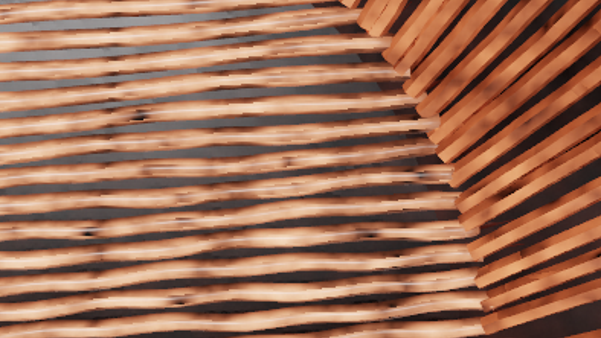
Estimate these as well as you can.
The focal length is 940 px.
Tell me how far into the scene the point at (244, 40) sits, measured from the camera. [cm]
about 16.1 centimeters
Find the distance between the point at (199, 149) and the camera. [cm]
about 16.4 centimeters
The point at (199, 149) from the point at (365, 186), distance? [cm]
about 3.0 centimeters
